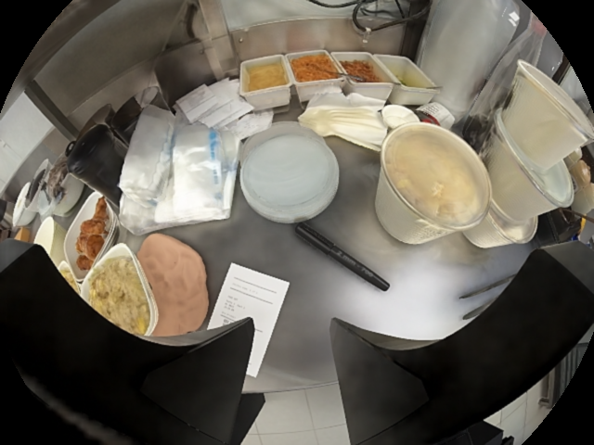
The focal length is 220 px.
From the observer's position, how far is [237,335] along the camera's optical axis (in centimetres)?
8.1

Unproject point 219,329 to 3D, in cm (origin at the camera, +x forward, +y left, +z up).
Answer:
(7.3, 2.9, -4.1)

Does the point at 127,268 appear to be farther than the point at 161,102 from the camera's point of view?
No

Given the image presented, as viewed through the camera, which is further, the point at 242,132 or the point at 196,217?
the point at 242,132

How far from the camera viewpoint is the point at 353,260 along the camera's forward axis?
0.249 metres

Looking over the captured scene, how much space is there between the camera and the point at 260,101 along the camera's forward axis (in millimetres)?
330

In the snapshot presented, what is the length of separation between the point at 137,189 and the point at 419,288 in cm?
41.2

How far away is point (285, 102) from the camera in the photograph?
345mm

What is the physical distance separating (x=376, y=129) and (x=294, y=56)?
233mm

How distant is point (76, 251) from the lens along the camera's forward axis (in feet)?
0.883

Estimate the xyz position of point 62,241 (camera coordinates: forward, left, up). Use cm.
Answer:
(25.5, 47.4, -3.8)

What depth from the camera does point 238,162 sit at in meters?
0.327

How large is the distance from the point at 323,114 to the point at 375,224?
0.684 ft

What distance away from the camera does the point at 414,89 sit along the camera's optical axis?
290 mm

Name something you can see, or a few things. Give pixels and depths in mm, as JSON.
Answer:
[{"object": "black jug", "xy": [102, 156], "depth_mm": 226}]

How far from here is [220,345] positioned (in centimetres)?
6.3

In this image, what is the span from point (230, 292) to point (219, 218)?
104 millimetres

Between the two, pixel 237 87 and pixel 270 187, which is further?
pixel 237 87
